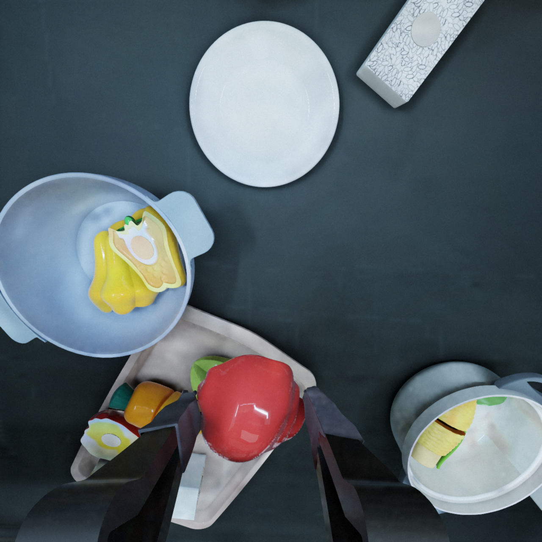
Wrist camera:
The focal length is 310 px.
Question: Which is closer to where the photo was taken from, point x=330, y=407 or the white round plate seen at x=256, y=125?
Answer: Point x=330, y=407

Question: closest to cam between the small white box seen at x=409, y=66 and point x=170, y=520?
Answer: Point x=170, y=520

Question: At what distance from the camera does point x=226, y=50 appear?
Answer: 7.9 inches

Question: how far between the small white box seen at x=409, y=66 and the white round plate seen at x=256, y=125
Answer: 4.0 inches

